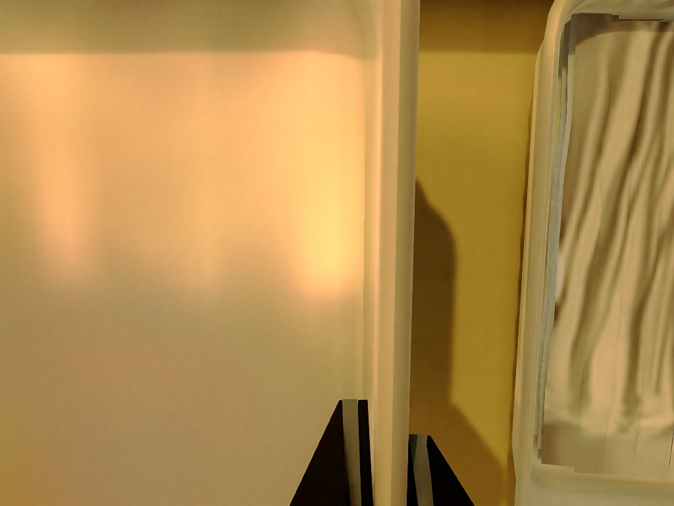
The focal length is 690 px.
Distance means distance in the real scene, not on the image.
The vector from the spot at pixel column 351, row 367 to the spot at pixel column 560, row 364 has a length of 143 millimeters.
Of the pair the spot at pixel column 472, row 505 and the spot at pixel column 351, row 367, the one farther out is the spot at pixel column 351, row 367.
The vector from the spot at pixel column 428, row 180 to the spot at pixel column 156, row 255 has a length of 155 millimeters.
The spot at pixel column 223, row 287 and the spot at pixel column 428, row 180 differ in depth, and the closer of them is the spot at pixel column 223, row 287.
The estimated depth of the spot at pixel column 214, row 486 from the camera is 181 millimeters.
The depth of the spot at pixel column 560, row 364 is 280 millimeters.
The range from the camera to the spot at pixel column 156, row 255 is 169 millimeters.
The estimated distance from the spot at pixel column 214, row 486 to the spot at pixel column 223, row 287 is 54 millimeters.
